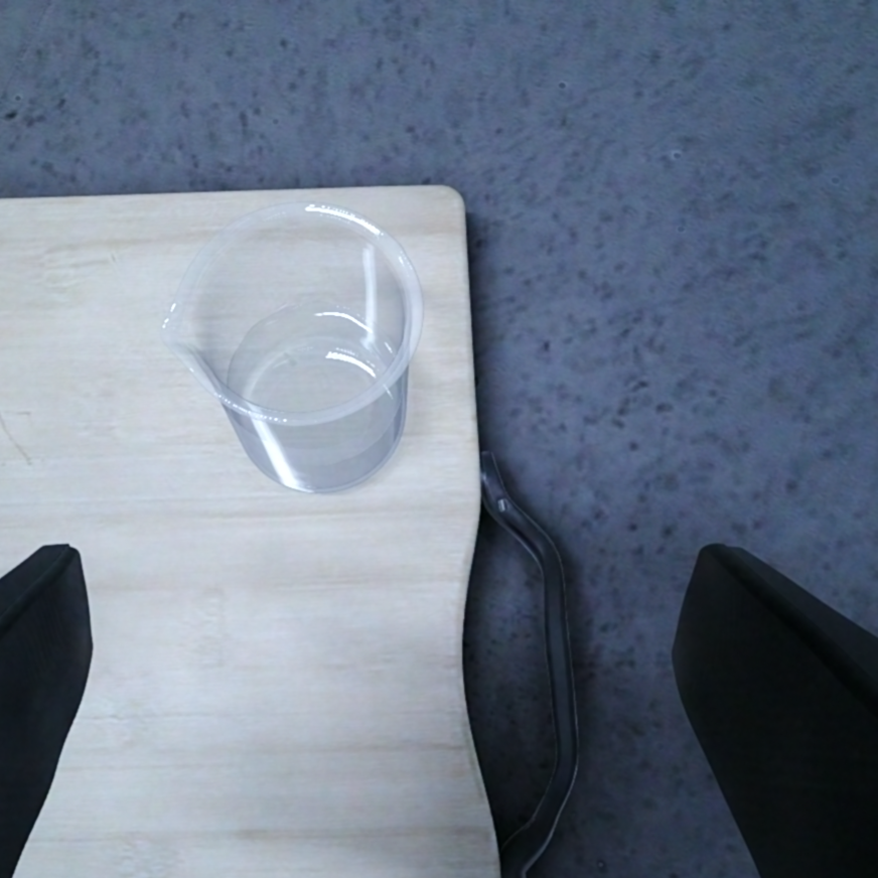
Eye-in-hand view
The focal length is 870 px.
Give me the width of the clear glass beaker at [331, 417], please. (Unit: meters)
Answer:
0.047 meters.
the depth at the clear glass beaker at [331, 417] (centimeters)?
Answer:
16.5 centimeters.
